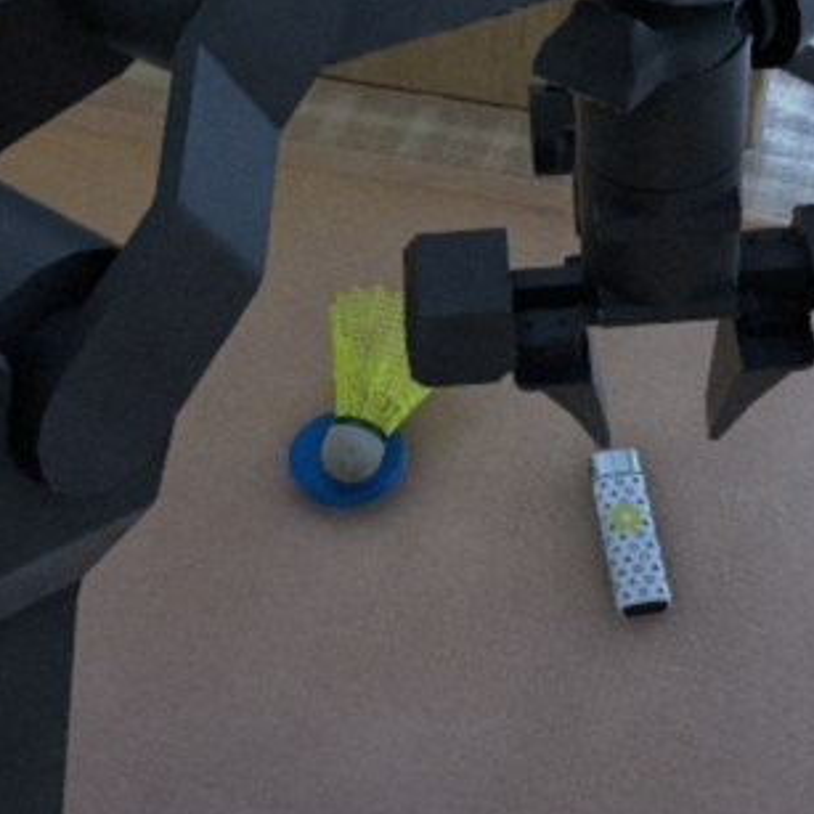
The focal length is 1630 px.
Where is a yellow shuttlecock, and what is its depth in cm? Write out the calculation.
Location: (364, 433)
Edges: (373, 474), (383, 289)
Apparent span = √((383 − 373)² + (474 − 289)²) = 185 px
Real span ≈ 8.3 cm
Depth = focal length × real span ÷ apparent span = 1630 × 8.3 ÷ 185 = 73.1 cm
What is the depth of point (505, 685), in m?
0.670
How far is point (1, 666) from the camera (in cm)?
34.4
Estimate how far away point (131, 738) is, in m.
0.659
